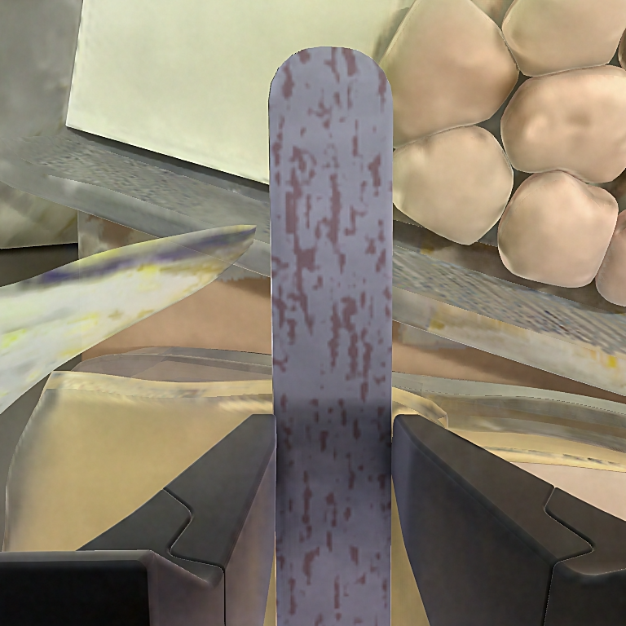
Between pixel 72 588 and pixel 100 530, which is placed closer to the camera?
pixel 72 588

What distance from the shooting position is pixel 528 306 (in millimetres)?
184

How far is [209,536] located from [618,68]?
0.537 ft

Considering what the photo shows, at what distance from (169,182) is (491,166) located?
100mm

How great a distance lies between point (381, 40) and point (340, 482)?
0.140 meters

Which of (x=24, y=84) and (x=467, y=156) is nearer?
(x=467, y=156)

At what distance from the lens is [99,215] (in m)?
0.191

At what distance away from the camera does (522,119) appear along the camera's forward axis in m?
0.171

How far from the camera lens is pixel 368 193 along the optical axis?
10.5 centimetres

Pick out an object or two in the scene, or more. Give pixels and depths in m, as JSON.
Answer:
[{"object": "clear bag", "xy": [29, 345], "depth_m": 0.152}, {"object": "spreader", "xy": [346, 222], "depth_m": 0.105}, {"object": "wonton", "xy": [592, 140], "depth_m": 0.165}]

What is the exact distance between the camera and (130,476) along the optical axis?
0.145 m

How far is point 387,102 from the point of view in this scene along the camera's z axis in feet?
0.340

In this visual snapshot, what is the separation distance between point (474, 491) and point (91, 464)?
0.101 metres

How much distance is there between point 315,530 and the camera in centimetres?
10.9

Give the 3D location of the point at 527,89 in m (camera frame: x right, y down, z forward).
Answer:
(0.057, -0.059, 0.173)

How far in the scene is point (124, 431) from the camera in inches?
5.77

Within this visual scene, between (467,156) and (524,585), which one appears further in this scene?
(467,156)

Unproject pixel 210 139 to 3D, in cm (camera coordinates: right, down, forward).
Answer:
(-3.3, -5.5, 20.8)
